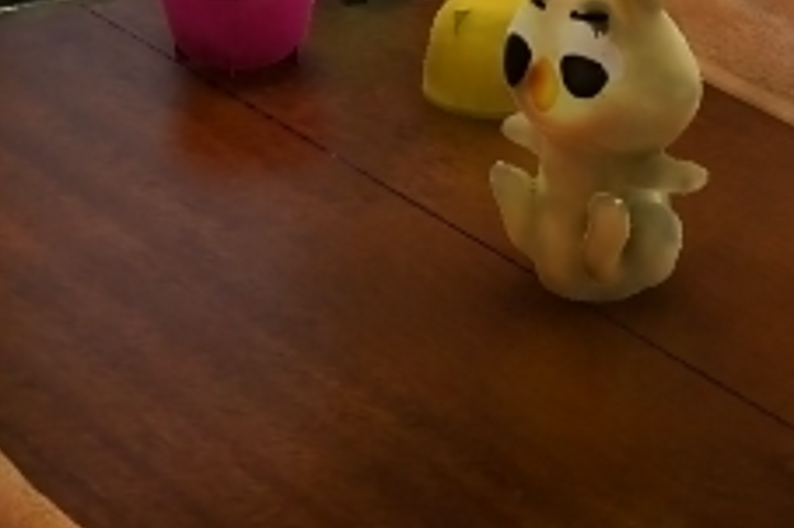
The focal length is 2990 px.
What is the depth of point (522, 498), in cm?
78.9
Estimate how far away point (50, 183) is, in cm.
100.0
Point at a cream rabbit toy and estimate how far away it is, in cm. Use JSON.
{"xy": [624, 106], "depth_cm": 85.7}
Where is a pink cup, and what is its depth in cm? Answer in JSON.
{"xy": [222, 29], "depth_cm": 106.9}
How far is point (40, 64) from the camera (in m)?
1.105
